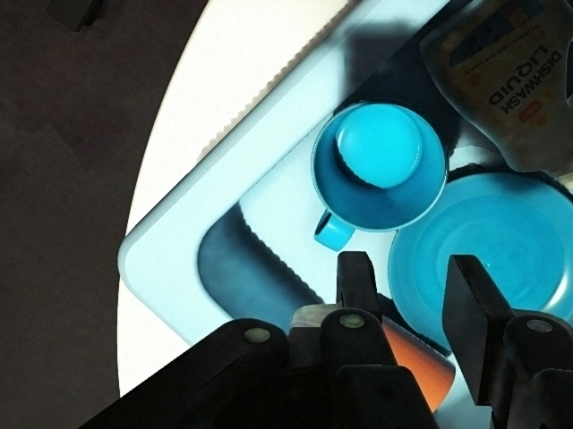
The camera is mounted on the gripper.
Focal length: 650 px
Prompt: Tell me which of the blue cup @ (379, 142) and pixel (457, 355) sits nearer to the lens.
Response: Pixel (457, 355) is closest.

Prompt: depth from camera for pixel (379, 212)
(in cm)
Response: It's roughly 30.1 cm from the lens.

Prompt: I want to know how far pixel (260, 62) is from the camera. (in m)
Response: Around 0.349 m.

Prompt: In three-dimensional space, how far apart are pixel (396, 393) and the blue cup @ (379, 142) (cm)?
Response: I get 22.5 cm.

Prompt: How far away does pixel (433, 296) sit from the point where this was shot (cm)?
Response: 33.2 cm, roughly.

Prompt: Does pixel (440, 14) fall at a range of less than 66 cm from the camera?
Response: Yes

